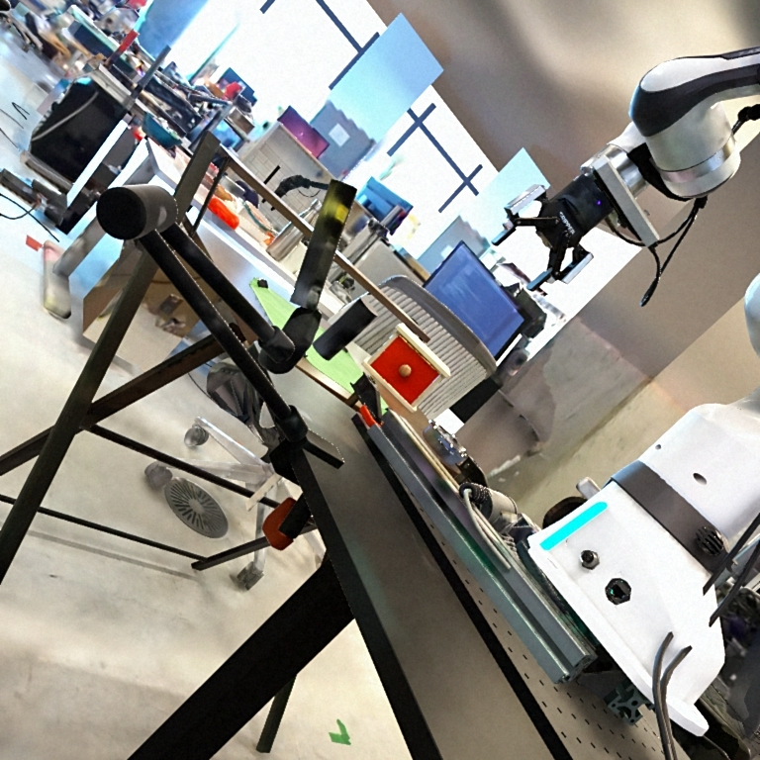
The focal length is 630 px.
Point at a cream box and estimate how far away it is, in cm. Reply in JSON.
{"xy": [405, 362], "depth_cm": 127.6}
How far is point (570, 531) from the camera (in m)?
0.606
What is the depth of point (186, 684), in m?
1.288
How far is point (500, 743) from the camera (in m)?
0.401
